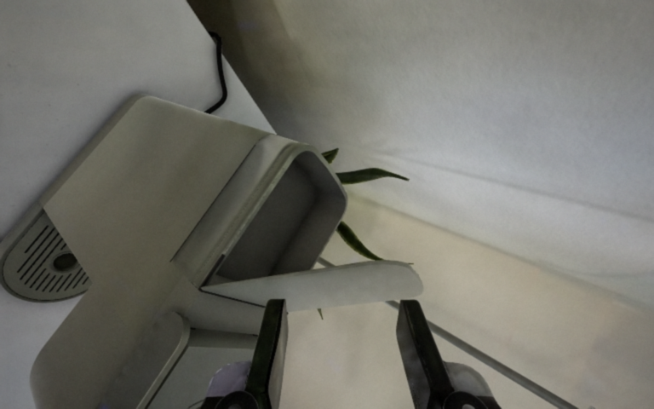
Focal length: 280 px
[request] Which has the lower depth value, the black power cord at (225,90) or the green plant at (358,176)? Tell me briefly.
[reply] That's the green plant.
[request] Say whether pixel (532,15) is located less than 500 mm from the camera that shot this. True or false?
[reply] true
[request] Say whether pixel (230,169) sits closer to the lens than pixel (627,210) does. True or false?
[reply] true
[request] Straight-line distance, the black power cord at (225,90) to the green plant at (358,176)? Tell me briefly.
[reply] Close to 248 mm.
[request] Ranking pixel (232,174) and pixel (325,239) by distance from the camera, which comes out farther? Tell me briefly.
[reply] Pixel (325,239) is farther.
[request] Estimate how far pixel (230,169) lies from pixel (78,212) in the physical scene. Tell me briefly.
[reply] Best guess: 176 mm.
